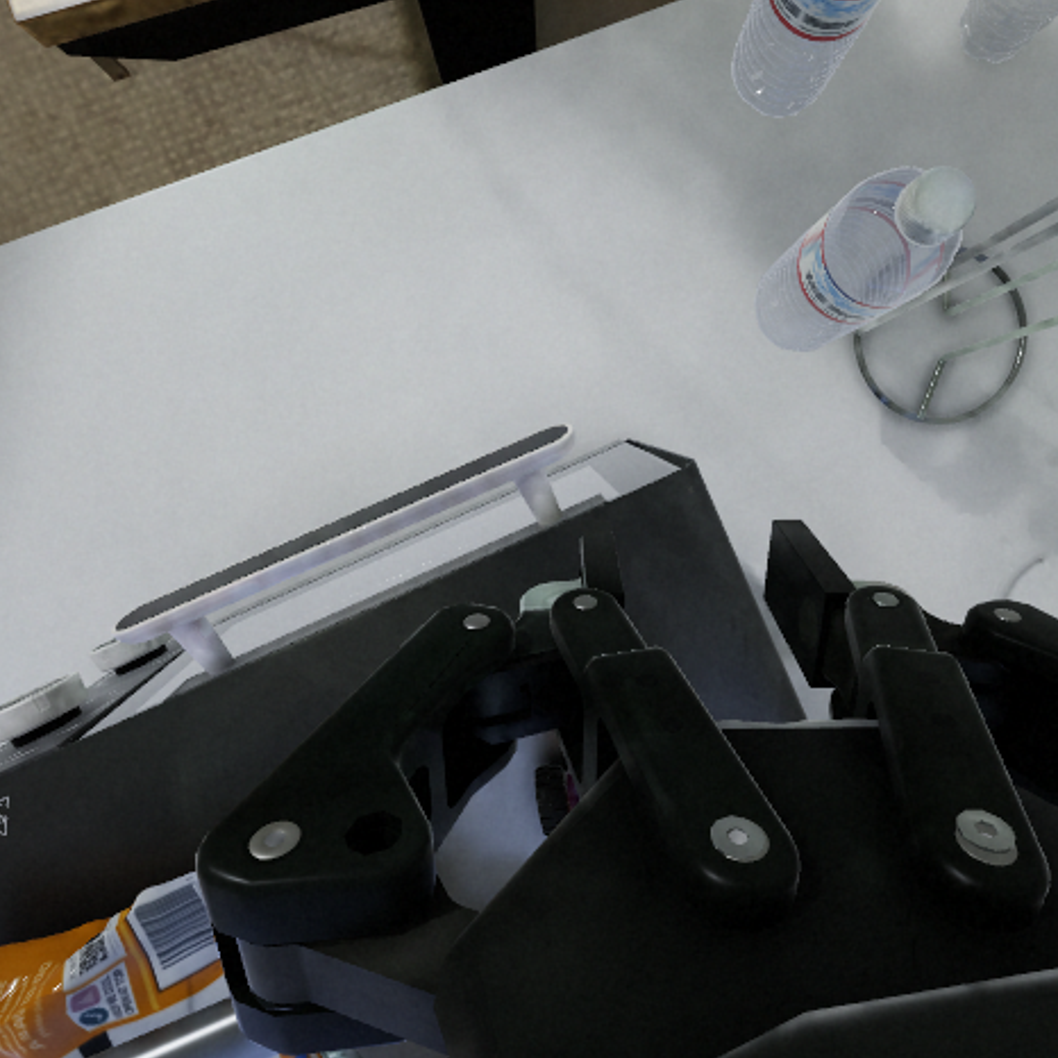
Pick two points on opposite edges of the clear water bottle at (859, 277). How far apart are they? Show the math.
Actual size ~ 6.0 cm
Edge pixels: (823, 218), (883, 315)
Apparent size = sqrt((883 - 823)**2 + (315 - 218)**2) = 114 px
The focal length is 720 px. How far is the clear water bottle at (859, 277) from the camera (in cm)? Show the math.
Depth = focal length * actual size / apparent size = 720 * 6.0 / 114 = 37.9 cm
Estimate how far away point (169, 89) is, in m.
1.151
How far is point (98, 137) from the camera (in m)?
1.150
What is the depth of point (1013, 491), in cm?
52.0
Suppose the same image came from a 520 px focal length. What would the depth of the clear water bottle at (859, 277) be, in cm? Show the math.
Depth = focal length * actual size / apparent size = 520 * 6.0 / 114 = 27.4 cm
